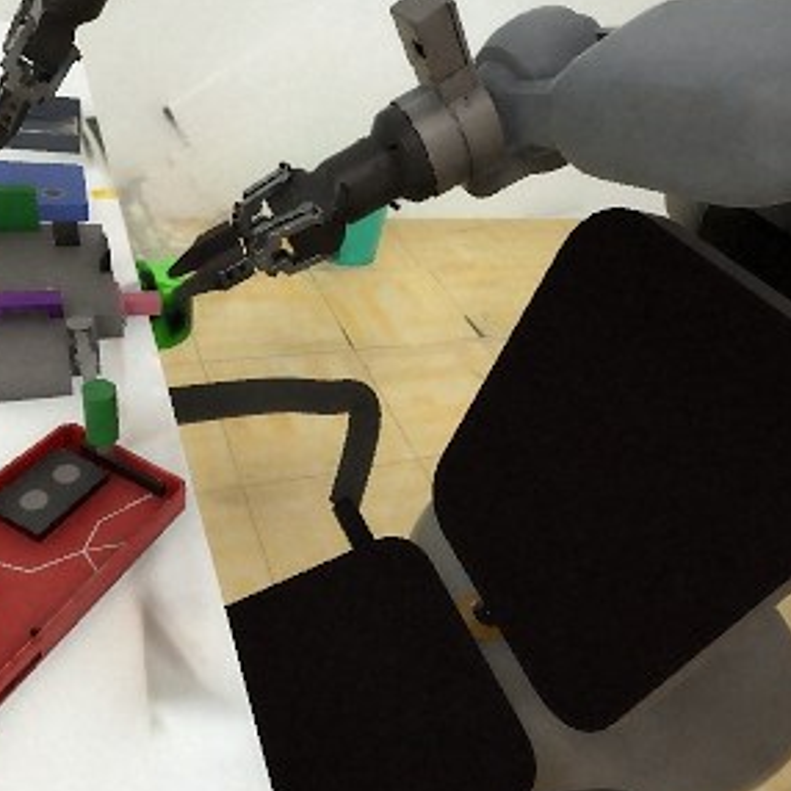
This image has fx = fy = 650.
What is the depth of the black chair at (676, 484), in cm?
56.8
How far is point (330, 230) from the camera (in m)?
0.439
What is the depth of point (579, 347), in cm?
62.0
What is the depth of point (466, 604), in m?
0.884
